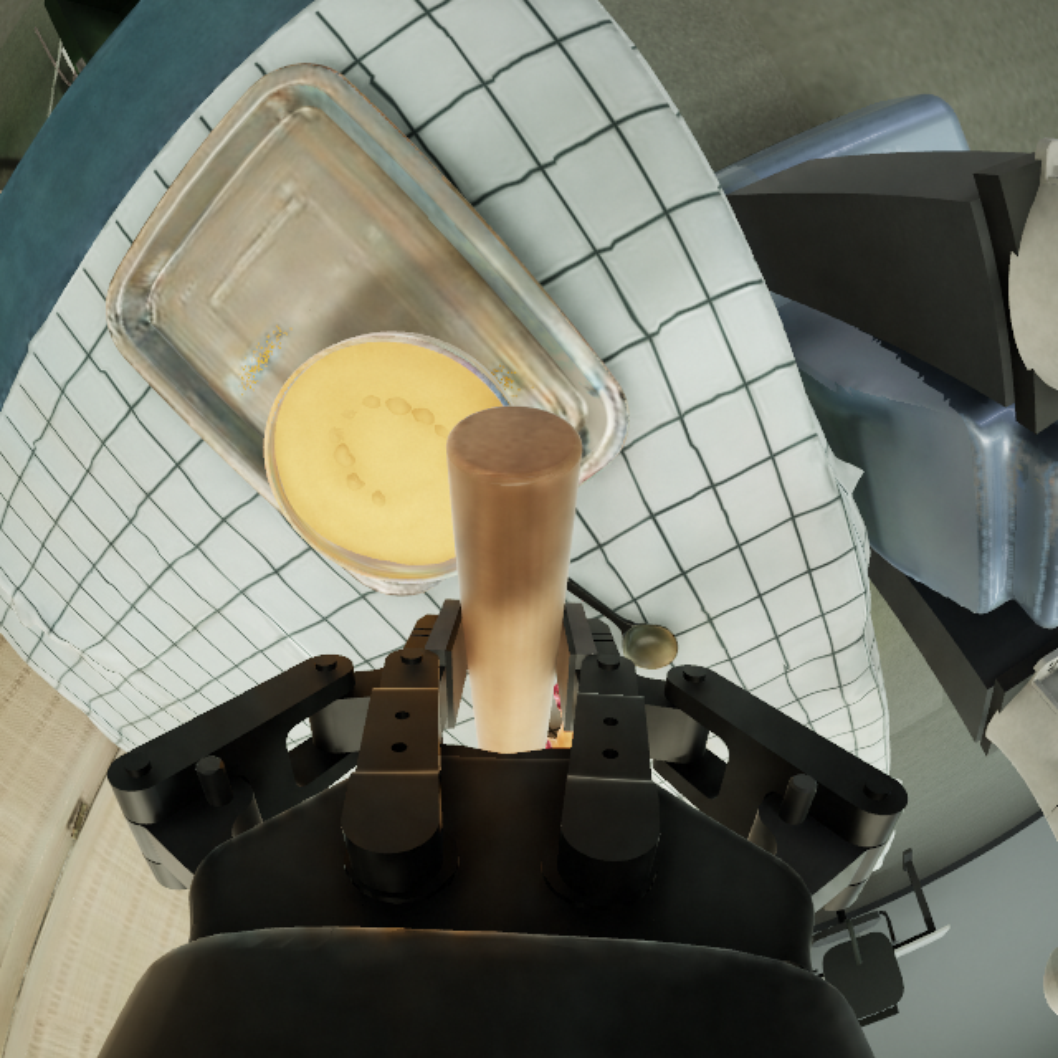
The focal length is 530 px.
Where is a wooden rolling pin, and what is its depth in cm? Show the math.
Location: (508, 574)
Opposite edges: (458, 579), (567, 579)
Apparent span = 567 - 458 = 109 px
Actual span ≈ 2.5 cm
Distance from the camera = focal length · actual span / apparent span = 530 · 2.5 / 109 = 12.2 cm
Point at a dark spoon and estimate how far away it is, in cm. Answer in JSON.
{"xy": [662, 643], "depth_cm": 34.1}
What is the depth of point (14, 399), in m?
0.240
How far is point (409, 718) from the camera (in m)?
0.082
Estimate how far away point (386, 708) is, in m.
0.084
